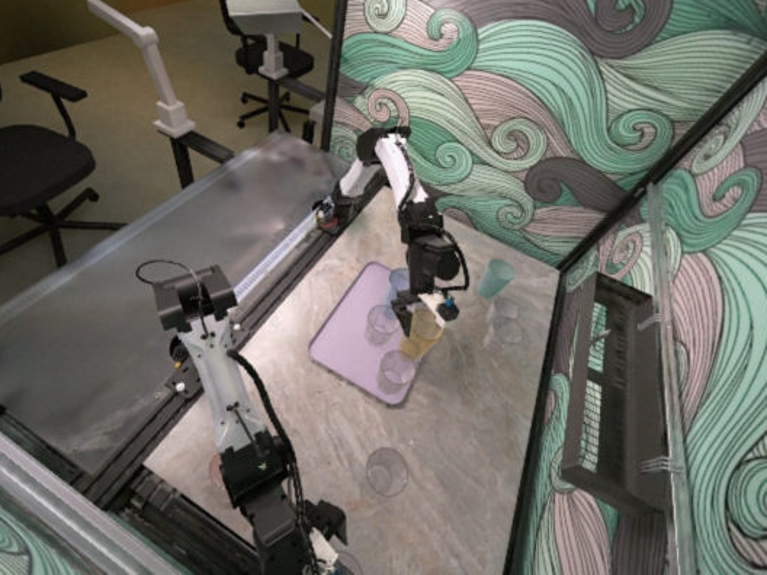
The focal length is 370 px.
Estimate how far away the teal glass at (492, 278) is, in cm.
112.8
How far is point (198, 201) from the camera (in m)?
1.17
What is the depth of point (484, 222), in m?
1.37
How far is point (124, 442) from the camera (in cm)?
72.2
